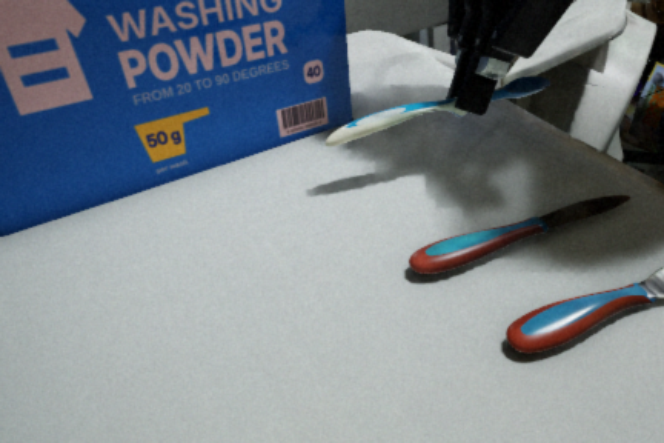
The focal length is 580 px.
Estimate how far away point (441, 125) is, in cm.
46.7
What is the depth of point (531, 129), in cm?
45.4
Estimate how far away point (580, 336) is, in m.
0.289
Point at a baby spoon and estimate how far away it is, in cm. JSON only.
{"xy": [348, 129], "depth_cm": 37.8}
